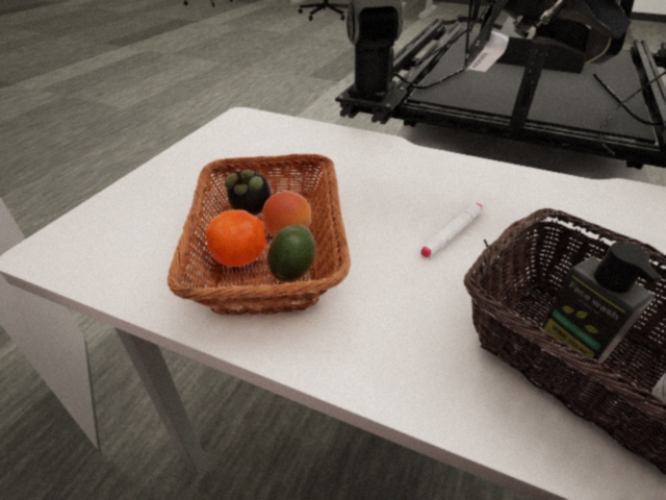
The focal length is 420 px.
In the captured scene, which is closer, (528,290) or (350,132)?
(528,290)

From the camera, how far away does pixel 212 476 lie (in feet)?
3.526

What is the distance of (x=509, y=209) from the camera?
67.4 cm

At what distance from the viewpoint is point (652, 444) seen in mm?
347

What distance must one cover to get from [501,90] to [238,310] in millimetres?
863

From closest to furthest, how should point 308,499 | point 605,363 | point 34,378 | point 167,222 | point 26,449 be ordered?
point 605,363 < point 167,222 < point 308,499 < point 26,449 < point 34,378

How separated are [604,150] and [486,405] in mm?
670

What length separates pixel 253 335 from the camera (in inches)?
18.92

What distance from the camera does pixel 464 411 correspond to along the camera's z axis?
1.353ft

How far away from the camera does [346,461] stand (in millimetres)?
1104

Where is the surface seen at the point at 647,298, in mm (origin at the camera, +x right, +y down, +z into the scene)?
(277, 43, 372)

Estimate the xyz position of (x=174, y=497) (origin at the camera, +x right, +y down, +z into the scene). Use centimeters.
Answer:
(-38.9, 60.6, 103.7)

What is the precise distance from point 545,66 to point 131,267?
1.134 m

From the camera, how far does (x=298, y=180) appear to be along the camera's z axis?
67.1 centimetres

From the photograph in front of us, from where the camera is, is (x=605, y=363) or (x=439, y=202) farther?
(x=439, y=202)

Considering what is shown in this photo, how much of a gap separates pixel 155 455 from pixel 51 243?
753 millimetres

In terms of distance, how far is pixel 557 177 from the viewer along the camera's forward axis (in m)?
0.751
